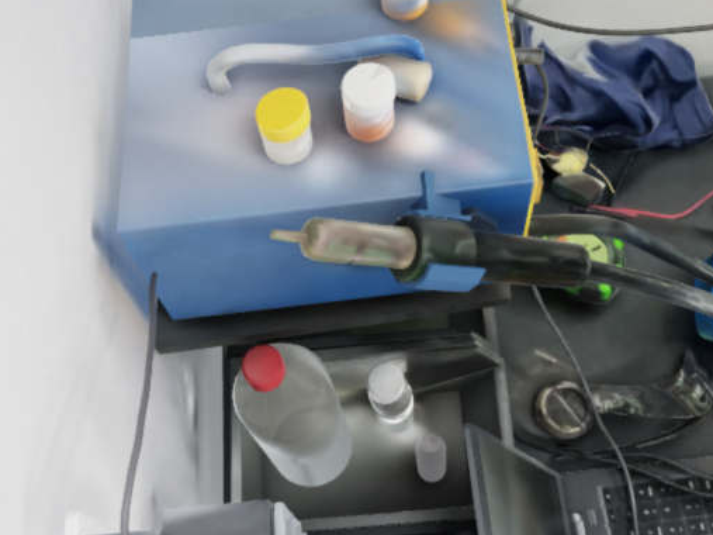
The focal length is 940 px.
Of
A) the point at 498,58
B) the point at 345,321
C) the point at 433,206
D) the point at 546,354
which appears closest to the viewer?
the point at 433,206

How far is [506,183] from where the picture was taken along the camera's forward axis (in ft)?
1.783

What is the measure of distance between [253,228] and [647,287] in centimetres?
25.8

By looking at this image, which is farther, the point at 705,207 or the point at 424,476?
the point at 705,207

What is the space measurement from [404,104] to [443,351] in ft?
0.912

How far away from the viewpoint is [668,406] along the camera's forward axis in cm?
84.6

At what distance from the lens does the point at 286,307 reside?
67.7 cm

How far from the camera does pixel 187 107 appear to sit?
58.6 cm

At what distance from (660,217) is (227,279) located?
517mm

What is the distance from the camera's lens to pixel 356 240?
496 millimetres

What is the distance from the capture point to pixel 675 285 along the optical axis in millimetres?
618

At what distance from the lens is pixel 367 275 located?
0.633 meters

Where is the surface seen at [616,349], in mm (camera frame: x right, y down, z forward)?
(249, 79, 897)

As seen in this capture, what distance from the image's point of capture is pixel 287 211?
549mm

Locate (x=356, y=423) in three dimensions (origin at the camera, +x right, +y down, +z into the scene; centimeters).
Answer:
(0.0, 14.6, 88.3)

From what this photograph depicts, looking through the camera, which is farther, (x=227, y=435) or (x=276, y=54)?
(x=227, y=435)

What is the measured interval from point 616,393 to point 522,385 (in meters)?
0.086

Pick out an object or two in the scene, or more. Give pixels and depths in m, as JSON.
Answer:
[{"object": "dark glossy strap", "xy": [695, 389], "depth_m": 0.852}, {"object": "red capped clear bottle", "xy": [305, 458], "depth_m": 0.763}]
